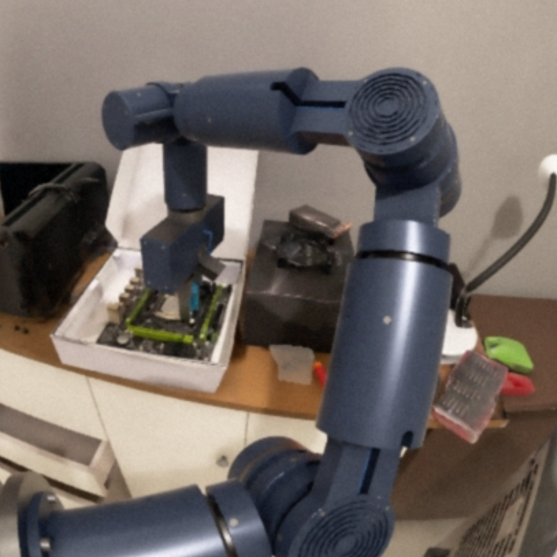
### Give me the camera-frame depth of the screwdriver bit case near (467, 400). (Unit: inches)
Approximately 20.9 in

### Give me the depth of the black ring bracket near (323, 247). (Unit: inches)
Approximately 27.1 in

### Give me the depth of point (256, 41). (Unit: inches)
Approximately 26.3 in

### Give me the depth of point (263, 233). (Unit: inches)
Approximately 28.9 in

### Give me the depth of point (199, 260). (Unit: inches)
Approximately 21.1 in

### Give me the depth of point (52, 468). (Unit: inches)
Approximately 26.8 in

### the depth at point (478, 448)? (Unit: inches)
Approximately 37.4 in

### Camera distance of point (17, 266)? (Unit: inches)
Approximately 21.7 in

